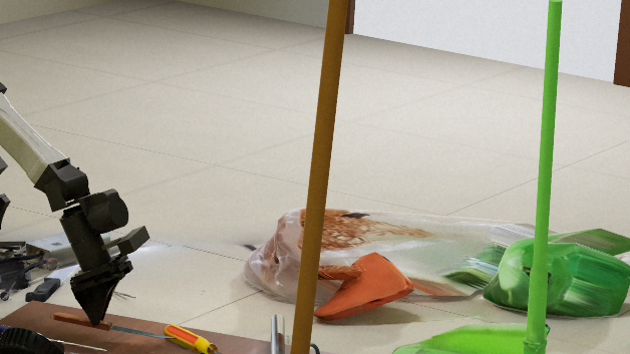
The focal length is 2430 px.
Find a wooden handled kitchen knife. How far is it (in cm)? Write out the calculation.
Position in the image: (65, 316)
Edges: (51, 314), (169, 338)
Size in the image = √((169 − 51)² + (338 − 314)²) = 120 px
Real size ≈ 22.3 cm
Depth = focal length × real size ÷ size in the image = 2430 × 22.3 ÷ 120 = 451.6 cm
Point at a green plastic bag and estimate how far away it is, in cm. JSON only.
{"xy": [585, 274], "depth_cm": 483.8}
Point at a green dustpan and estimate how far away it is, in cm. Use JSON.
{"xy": [455, 351], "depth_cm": 458.3}
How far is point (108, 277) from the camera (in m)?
4.347
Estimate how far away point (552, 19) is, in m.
4.191
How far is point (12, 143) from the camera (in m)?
4.356
